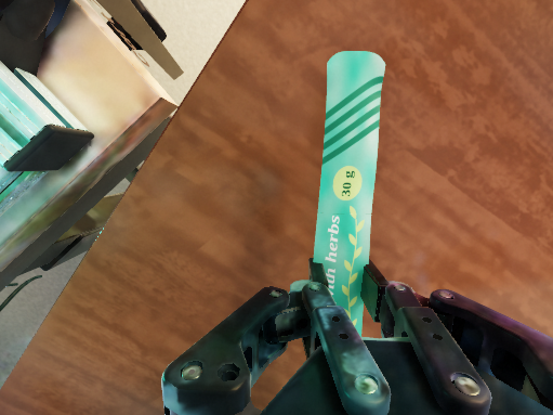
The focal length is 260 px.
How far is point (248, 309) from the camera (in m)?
0.101
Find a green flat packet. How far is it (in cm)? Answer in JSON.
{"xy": [363, 108], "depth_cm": 13.9}
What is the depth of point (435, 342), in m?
0.081
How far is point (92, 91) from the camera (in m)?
0.181
